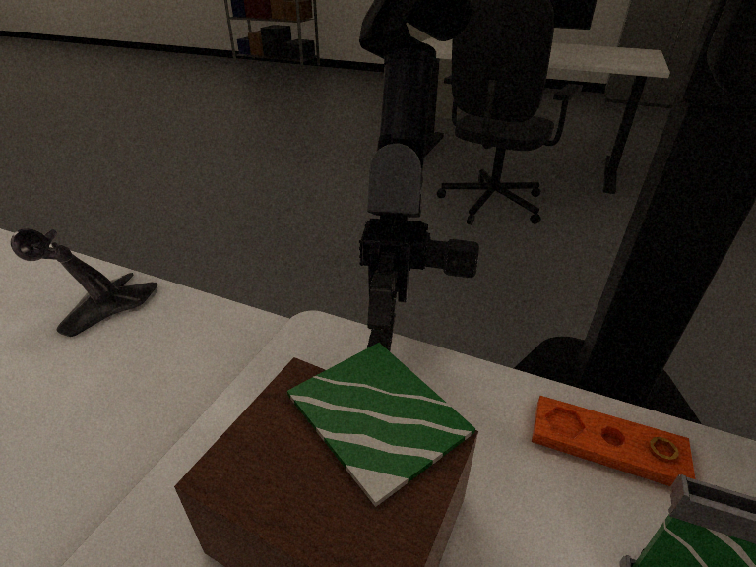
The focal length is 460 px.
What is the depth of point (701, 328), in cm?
189.4
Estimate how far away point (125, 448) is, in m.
0.619
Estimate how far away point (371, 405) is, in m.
0.464
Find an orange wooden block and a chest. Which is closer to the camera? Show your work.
Orange wooden block: at (621, 435), depth ≈ 57.1 cm
Chest: at (290, 485), depth ≈ 40.1 cm
Comparison: 40.1 < 57.1
Closer: chest
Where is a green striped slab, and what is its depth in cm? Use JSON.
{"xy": [362, 433], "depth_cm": 43.6}
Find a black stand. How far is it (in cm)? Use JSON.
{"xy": [106, 290], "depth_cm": 82.4}
